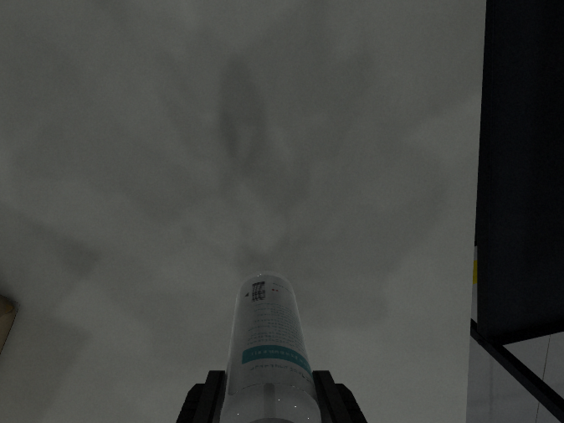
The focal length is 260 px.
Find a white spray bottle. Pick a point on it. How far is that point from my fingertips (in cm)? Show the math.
Where the fingertips would meet: at (269, 397), depth: about 11.2 cm
White spray bottle: at (273, 389), depth: about 9.2 cm
Ahead = object depth - fingertip depth = 9.2 - 11.2 = -2.0 cm
Right of the fingertips: about 0.1 cm
Down from the fingertips: about -1.5 cm
Distance = sqrt(ahead^2 + right^2 + down^2) = sqrt((-2.0)^2 + 0.1^2 + (-1.5)^2) = 2.5 cm
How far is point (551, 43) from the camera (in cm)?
33.8
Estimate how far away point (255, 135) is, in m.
0.180
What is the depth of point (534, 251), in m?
0.456
